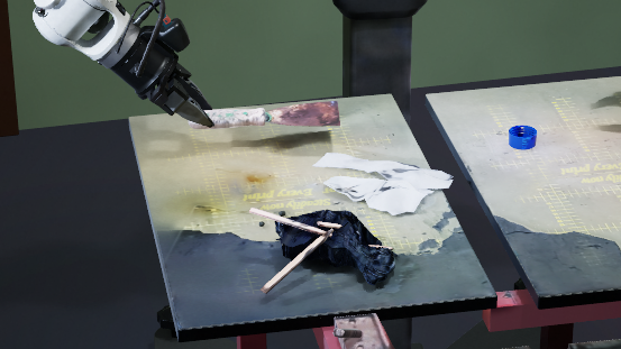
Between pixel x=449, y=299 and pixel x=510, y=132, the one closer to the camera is pixel x=449, y=299.
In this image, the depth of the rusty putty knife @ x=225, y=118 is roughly 2.7 m.
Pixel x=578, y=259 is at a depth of 2.5 m.
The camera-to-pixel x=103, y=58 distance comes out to 2.7 m.
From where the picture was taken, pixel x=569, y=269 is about 2.5 m away.
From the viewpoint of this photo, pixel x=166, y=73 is 2.7 m away.
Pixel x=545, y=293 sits 2.4 m from the camera.
